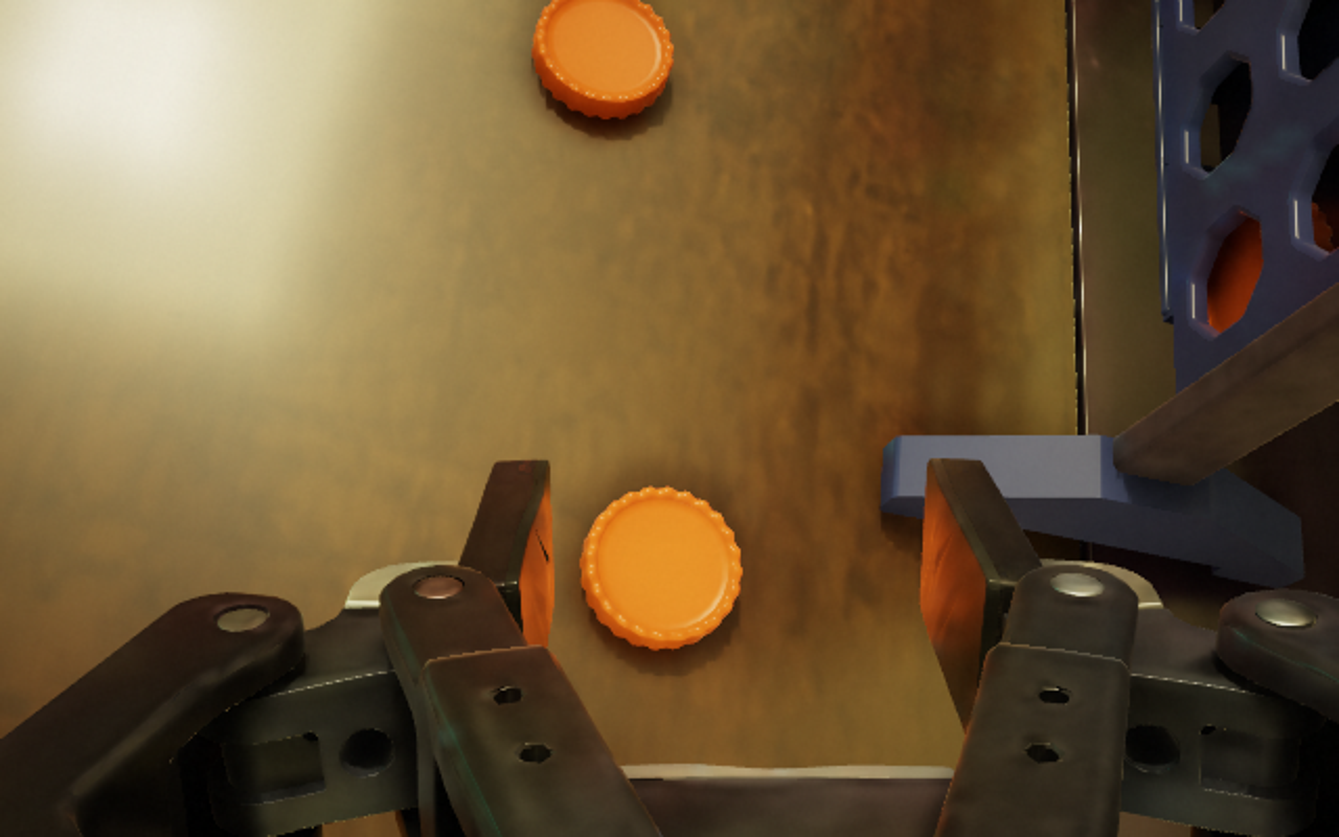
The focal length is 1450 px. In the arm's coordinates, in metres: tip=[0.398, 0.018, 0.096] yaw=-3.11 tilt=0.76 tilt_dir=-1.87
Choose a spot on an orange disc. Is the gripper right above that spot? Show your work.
Orange disc: at (651, 586)
Where the gripper would land: (567, 670)
Gap right in the picture ≈ 0.014 m
Gap up in the picture ≈ 0.016 m
Picture right, in the arm's axes = (cos(yaw), sin(yaw)) = (cos(-3.11), sin(-3.11)) = (-1.000, -0.032)
Picture up, in the arm's axes = (-sin(yaw), cos(yaw)) = (0.032, -1.000)
Move = gap right * picture right + gap up * picture up = 0.014 * (-1.000, -0.032) + 0.016 * (0.032, -1.000) = (-0.013, -0.016) m
Target = tip + move = (0.398, 0.018) + (-0.013, -0.016) = (0.385, 0.002) m
Length of the move = sqrt((-0.013)^2 + (-0.016)^2) = 0.021 m
Lined up (within 0.02 m)? 0.021 >= 0.02, so no
